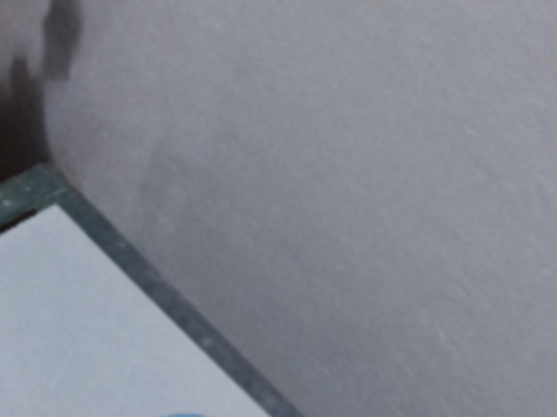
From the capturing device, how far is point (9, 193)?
32.9 centimetres

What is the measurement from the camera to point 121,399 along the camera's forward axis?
0.237 metres

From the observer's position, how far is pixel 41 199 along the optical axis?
0.333 meters

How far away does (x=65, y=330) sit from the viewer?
0.834 ft

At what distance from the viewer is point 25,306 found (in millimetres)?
257

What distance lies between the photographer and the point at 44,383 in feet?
0.756

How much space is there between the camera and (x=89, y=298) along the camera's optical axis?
0.892 ft

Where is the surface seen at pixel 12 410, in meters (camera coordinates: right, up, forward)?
(-0.128, -0.095, 0.216)

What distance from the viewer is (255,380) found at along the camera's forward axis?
285mm

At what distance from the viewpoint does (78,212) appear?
1.095 feet
